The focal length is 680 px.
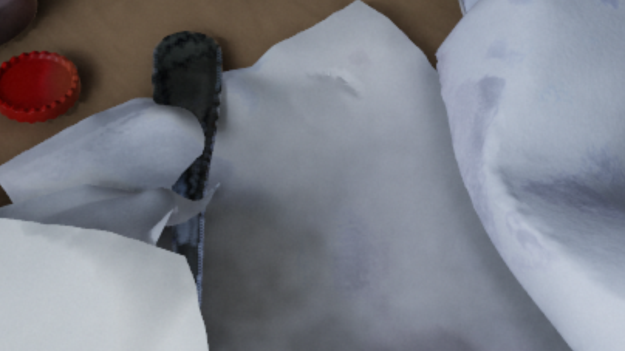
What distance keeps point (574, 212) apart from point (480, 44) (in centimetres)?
6.8

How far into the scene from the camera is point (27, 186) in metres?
0.204

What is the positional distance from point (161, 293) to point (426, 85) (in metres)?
0.150

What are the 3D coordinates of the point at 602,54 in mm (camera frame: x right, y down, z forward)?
(86, -36, 207)

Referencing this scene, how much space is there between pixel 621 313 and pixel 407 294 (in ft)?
0.206

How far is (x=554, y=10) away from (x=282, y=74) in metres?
0.097

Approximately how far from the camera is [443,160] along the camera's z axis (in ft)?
0.789

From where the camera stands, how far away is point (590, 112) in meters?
0.203

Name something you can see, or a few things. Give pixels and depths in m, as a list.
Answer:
- metal cutlery handle (184, 79): 0.242 m
- red disc (44, 81): 0.236 m

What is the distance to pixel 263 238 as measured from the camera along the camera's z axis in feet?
0.692

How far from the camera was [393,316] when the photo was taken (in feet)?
0.661

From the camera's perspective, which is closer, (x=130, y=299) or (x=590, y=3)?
(x=130, y=299)

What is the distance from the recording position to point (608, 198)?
18.9 centimetres

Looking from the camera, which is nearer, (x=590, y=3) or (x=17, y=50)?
(x=590, y=3)

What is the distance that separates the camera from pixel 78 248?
152mm

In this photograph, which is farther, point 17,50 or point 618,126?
point 17,50

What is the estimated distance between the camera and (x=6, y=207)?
7.80 inches

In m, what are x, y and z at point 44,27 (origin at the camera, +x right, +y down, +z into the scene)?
(-0.107, -0.059, 0.260)
